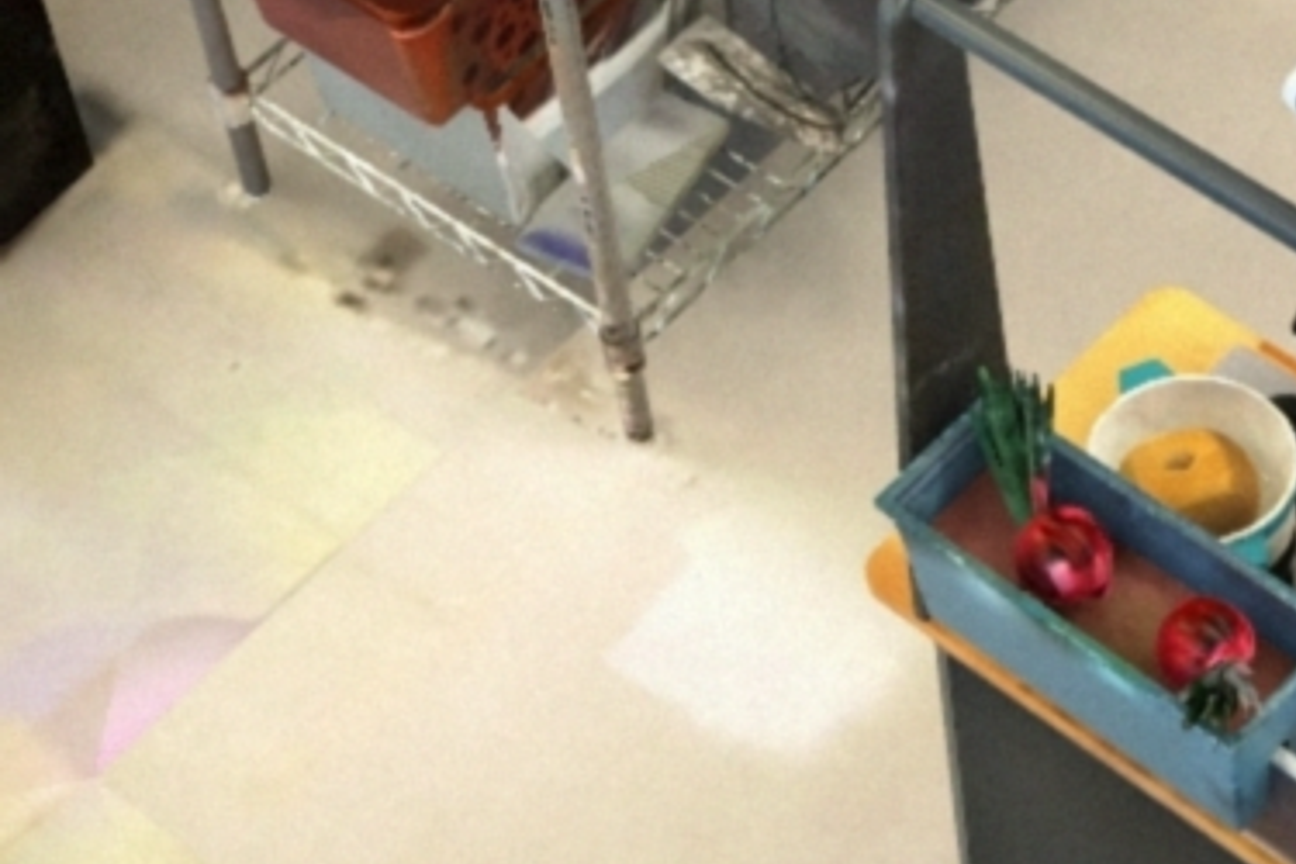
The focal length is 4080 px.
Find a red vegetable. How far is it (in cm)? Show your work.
Position in the image: (1211, 661)
Endpoints: (1170, 680), (1253, 646)
Apparent span = sqrt((1253 - 1170)^2 + (680 - 646)^2) = 90 px
Real span ≈ 4.8 cm
Depth = focal length * real span / apparent span = 4080 * 4.8 / 90 = 217.6 cm
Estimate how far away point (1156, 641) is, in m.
2.216
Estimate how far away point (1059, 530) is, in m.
2.241
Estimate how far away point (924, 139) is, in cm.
213.8
